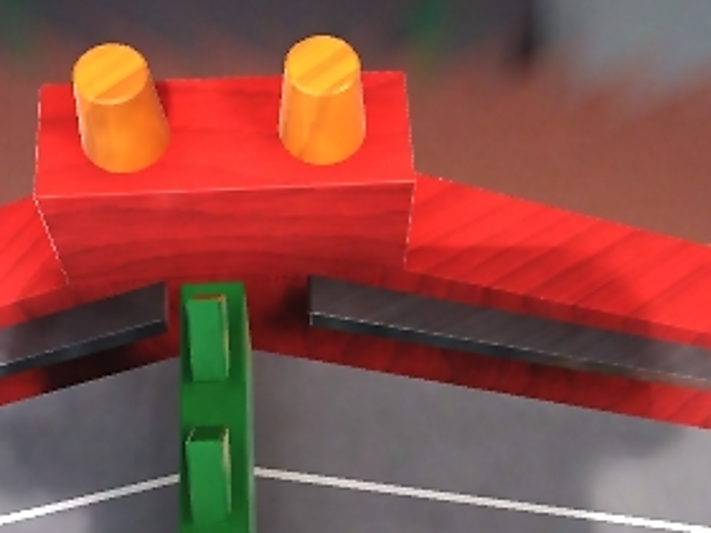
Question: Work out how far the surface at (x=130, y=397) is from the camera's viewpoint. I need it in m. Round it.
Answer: Roughly 0.13 m.

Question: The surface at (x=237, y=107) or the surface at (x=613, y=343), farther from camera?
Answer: It's the surface at (x=613, y=343).

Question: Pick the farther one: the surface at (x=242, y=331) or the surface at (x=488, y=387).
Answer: I'd go with the surface at (x=488, y=387).

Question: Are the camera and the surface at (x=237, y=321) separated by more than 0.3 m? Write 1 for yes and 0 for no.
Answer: 0

